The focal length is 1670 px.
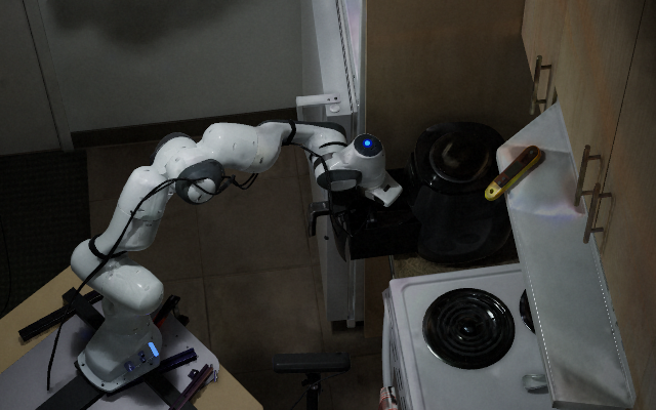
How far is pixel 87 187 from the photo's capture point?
18.136ft

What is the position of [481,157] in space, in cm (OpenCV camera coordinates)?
(38.0, -11.8, 413.3)

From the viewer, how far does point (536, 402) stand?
4.094 m

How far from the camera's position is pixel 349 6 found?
435.5cm

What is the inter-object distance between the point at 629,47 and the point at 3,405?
2038 millimetres

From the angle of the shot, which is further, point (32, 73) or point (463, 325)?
point (32, 73)

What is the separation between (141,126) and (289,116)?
496 millimetres

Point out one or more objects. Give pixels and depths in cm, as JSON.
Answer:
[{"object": "stove coil", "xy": [472, 326], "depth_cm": 420.0}, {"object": "cabinet door", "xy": [587, 78], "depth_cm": 333.4}]

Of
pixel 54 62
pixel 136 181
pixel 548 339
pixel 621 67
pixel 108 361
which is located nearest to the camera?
pixel 621 67

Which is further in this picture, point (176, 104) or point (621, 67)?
point (176, 104)

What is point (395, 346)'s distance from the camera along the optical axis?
423.8 centimetres

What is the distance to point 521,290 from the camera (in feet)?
13.991

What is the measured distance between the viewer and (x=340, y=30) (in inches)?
173.20

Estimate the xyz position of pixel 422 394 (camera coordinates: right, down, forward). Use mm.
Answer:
(234, 466, 4108)

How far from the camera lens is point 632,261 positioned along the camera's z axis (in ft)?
10.328

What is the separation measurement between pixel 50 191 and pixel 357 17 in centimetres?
161.1

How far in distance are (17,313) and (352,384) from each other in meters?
1.172

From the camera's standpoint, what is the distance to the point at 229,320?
5253 mm
